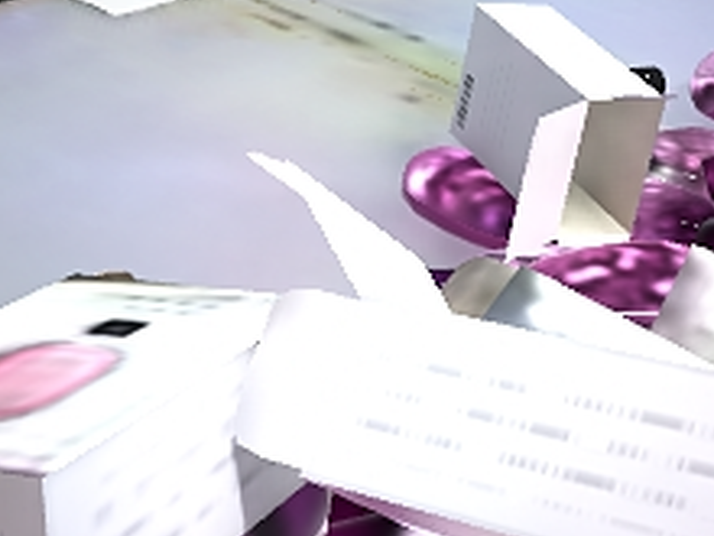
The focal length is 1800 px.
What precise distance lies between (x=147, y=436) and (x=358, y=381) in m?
0.03

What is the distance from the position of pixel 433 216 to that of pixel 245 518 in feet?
1.06

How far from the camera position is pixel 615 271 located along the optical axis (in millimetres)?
490

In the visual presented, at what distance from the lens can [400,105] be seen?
0.69 m

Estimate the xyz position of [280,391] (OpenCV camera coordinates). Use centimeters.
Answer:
(-1.1, 1.8, 26.5)

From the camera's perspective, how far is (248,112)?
0.67 m

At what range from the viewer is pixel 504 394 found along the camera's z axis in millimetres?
249

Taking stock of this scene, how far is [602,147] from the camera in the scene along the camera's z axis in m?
0.58

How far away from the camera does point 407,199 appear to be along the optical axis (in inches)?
23.56

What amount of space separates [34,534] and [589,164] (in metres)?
0.38

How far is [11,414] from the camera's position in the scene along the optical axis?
0.802 feet

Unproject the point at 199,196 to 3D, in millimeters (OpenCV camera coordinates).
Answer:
(-52, -24, 600)

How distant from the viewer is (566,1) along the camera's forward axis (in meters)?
0.82

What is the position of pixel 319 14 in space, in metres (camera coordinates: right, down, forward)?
(-0.016, -0.107, 0.762)

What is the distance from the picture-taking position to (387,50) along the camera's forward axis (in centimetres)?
73.6
